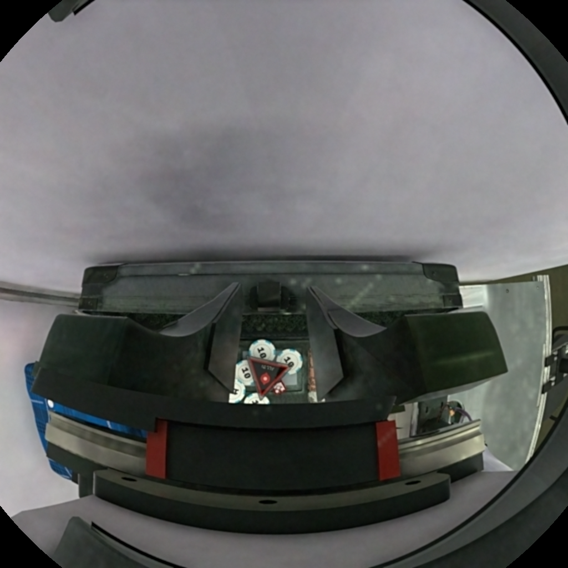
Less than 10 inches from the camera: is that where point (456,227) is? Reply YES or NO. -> YES
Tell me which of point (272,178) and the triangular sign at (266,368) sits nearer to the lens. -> Point (272,178) is the nearer one.
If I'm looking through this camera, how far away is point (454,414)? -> Looks like 41.2 centimeters.
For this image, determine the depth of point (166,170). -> The depth is 7.2 centimeters.
